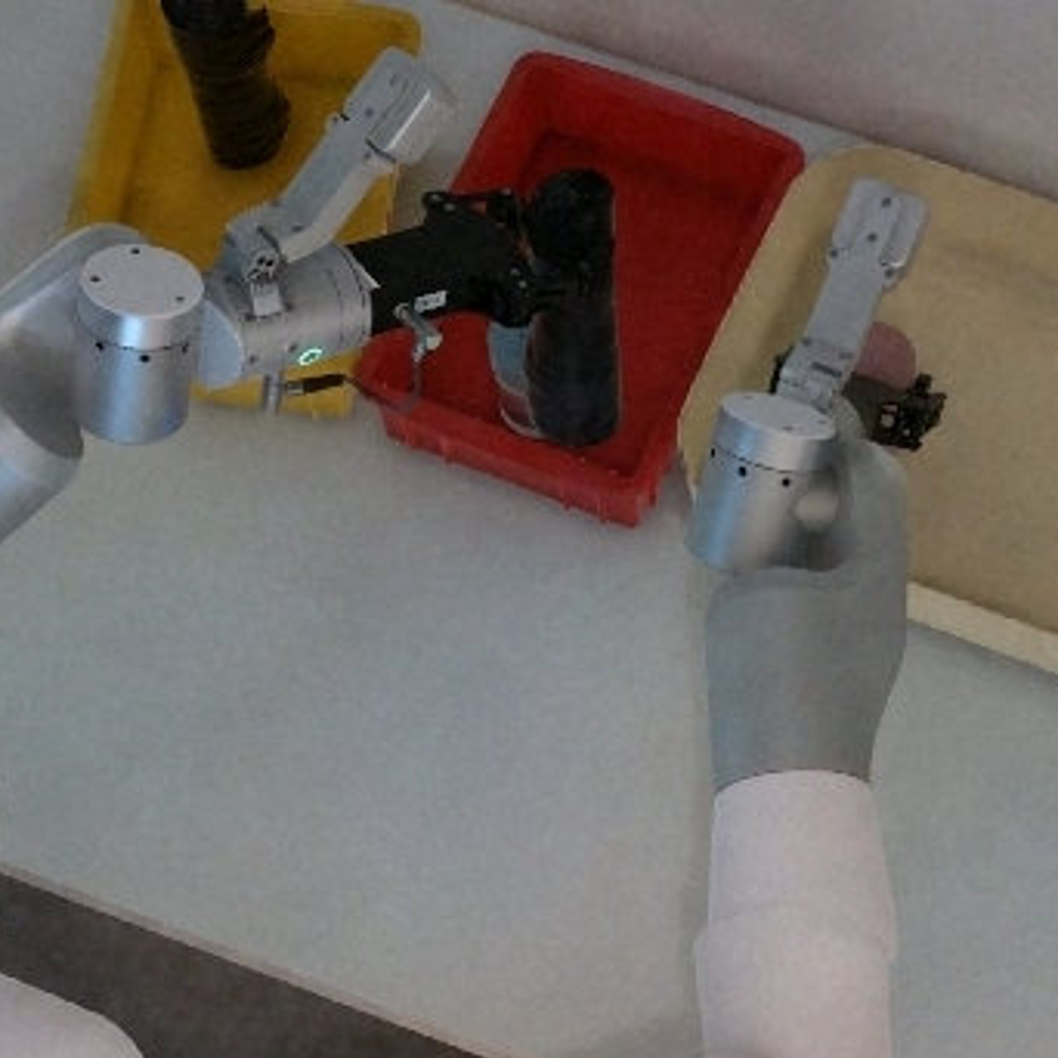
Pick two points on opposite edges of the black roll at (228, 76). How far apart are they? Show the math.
Real size: about 4.6 cm
Endpoints: (192, 89), (269, 63)
Apparent size = sqrt((269 - 192)^2 + (89 - 63)^2) = 81 px
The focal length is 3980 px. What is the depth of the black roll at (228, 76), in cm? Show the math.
Depth = focal length * real size / apparent size = 3980 * 4.6 / 81 = 226.0 cm
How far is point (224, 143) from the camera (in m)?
2.332
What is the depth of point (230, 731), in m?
2.219
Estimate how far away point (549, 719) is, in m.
2.217
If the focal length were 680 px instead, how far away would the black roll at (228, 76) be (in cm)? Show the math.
Depth = focal length * real size / apparent size = 680 * 4.6 / 81 = 38.6 cm
